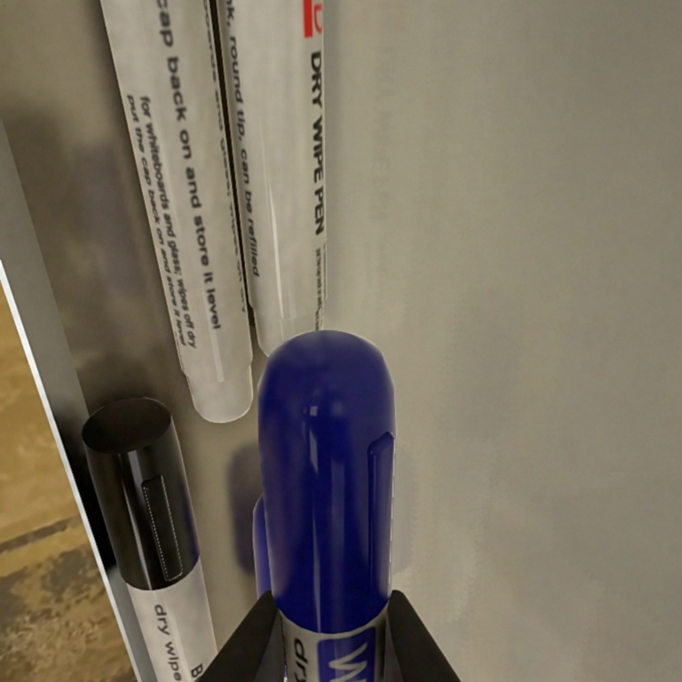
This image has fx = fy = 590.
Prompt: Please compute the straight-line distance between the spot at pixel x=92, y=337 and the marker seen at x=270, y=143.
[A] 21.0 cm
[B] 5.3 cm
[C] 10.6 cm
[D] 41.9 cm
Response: [B] 5.3 cm

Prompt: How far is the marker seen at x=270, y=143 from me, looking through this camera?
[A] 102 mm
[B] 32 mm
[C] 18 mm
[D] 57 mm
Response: [A] 102 mm

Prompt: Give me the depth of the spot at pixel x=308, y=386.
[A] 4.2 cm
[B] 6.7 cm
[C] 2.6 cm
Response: [B] 6.7 cm

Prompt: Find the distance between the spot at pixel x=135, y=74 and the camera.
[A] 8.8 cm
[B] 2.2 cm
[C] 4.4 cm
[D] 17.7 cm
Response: [A] 8.8 cm

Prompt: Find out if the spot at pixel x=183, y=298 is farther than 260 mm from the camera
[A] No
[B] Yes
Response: [A] No

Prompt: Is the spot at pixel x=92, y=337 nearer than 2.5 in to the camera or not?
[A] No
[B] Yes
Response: [A] No

